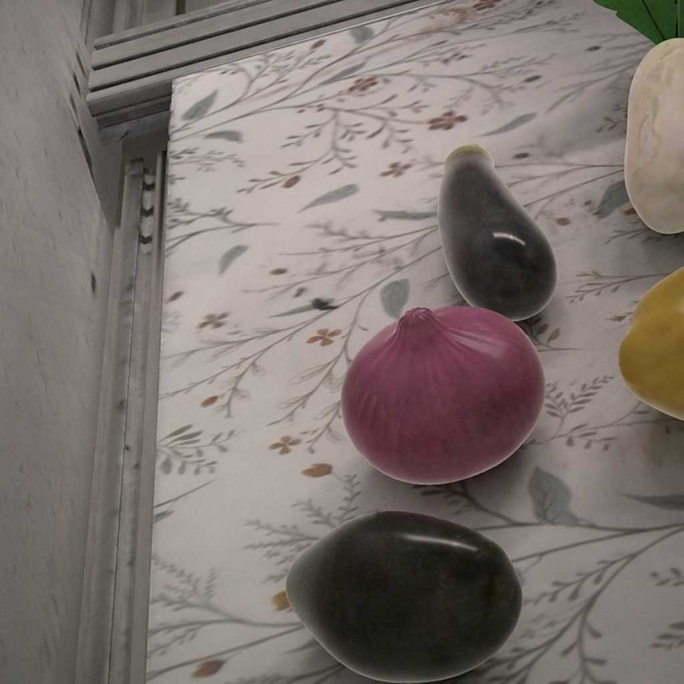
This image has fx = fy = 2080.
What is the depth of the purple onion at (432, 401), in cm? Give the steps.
True size ≈ 7.5 cm
Endpoints: (360, 453), (526, 335)
Size in the image = √((526 - 360)² + (453 - 335)²) = 204 px
Distance = focal length × true size / size in the image = 2080 × 7.5 / 204 = 76.5 cm
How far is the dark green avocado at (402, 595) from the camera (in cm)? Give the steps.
True size ≈ 5.5 cm
Endpoints: (382, 680), (423, 514)
Size in the image = √((423 - 382)² + (680 - 514)²) = 171 px
Distance = focal length × true size / size in the image = 2080 × 5.5 / 171 = 66.9 cm
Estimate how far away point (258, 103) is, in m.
1.104
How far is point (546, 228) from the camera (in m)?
0.914
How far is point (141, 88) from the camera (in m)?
1.167
